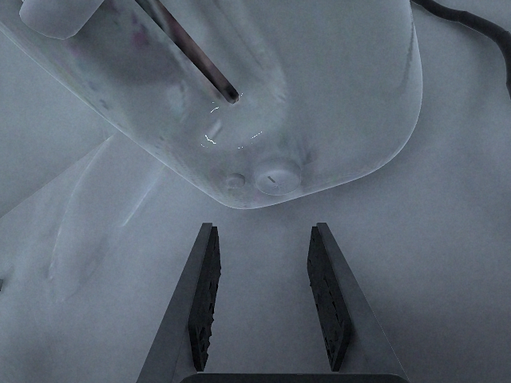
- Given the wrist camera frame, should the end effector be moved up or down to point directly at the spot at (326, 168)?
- up
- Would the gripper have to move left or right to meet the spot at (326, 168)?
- right
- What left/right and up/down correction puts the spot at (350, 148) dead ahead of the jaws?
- right: 35 mm; up: 40 mm
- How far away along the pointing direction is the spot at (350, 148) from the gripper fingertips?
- 13 mm
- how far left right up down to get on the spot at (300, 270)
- right: 21 mm; down: 32 mm
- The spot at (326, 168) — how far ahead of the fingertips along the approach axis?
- 19 mm
